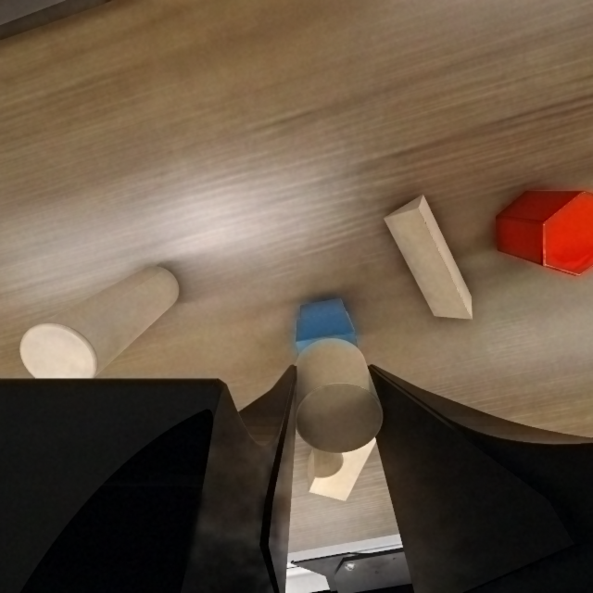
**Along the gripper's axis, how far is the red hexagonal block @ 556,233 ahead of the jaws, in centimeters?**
5.9 cm

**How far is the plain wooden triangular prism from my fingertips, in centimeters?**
10.0 cm

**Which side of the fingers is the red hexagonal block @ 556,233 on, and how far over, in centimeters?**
11.5 cm right

